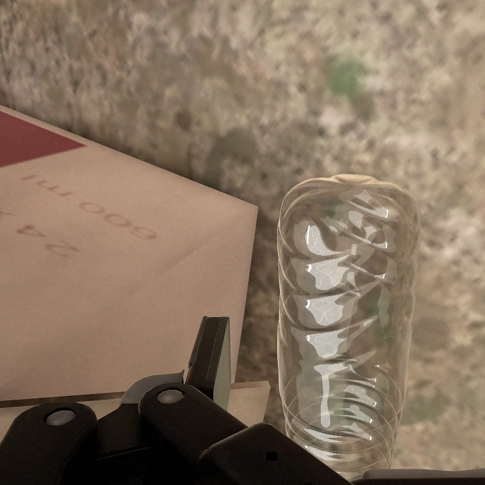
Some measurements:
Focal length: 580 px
If I want the jaws centered on the clear plastic bottle @ (366, 244) vertically in the wrist view, how far up or down do I go? Report lengths in inches.
Up 0.2 inches
Across and up/down, how far is the spot at (66, 376) from where the TCP is pointing? Report lengths in inches.
Left 4.3 inches and down 1.4 inches
From where this photo was taken, how far away is the clear plastic bottle @ (366, 244)? Report lengths in inches.
Approx. 9.1 inches
